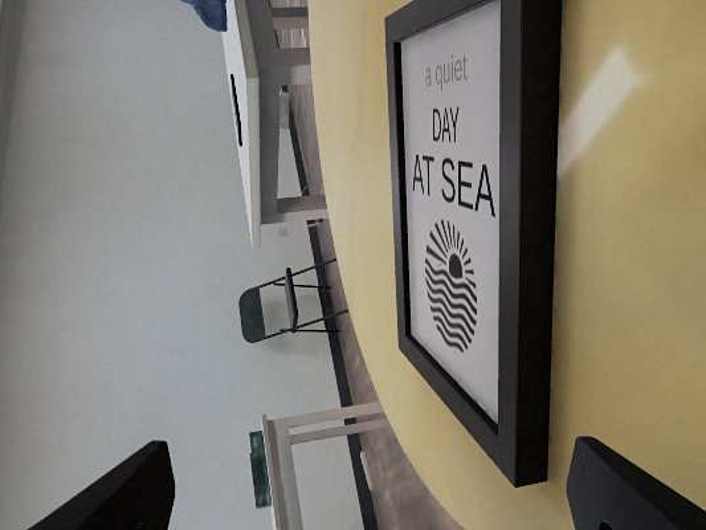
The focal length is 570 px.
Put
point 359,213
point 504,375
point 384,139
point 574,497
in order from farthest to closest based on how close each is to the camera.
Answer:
point 359,213 > point 384,139 > point 504,375 > point 574,497

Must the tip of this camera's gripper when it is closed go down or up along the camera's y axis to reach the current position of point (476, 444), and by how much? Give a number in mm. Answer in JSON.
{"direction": "down", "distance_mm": 58}

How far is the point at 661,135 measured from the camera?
6.14 inches

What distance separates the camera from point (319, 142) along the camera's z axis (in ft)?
2.15

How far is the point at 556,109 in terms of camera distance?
0.20 m

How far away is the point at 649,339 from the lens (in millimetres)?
170

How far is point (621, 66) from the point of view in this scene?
0.550ft

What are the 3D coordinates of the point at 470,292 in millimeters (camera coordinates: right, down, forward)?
(55, 13, 264)

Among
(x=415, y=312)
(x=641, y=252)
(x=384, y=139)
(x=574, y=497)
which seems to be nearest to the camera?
(x=574, y=497)

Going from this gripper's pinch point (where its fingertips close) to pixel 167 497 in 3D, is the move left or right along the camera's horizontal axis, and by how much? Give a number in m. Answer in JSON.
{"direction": "left", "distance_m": 0.039}

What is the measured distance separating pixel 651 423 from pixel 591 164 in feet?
0.27

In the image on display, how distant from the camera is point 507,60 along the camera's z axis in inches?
7.85

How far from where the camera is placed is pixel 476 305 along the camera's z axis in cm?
26.0

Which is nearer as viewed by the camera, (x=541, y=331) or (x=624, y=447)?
(x=624, y=447)

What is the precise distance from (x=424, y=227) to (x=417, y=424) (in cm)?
16.5

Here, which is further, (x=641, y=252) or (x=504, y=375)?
(x=504, y=375)

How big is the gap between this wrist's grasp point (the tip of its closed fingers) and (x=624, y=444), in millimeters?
116

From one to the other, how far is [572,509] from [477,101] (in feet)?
0.56

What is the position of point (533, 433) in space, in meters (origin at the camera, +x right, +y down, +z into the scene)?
(0.072, 0.068, 0.229)

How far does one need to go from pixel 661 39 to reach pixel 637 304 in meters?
0.07

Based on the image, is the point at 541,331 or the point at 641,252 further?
the point at 541,331

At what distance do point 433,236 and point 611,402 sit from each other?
134 mm

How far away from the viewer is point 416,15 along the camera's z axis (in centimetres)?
27.8

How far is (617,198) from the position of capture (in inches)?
6.93

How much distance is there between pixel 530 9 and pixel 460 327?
0.15 meters

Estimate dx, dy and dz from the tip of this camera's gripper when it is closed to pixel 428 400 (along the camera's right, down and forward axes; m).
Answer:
(0.047, 0.051, 0.267)

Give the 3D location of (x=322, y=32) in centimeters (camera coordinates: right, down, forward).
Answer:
(-3.0, -23.3, 57.2)
